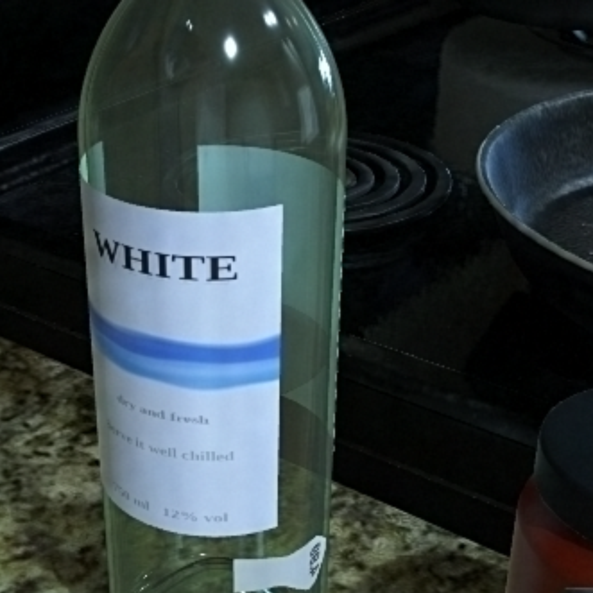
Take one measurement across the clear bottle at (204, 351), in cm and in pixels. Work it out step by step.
Actual span ≈ 7.3 cm
Edges: (91, 351), (338, 351)
Span in pixels = 338 - 91 = 247 px
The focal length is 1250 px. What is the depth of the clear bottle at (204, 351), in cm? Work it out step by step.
Distance = focal length × actual span / span in pixels = 1250 × 7.3 / 247 = 36.9 cm
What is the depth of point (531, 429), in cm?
45.3
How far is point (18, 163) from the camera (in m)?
0.705
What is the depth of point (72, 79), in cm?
74.1
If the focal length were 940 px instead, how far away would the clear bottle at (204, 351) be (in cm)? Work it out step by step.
Distance = focal length × actual span / span in pixels = 940 × 7.3 / 247 = 27.8 cm
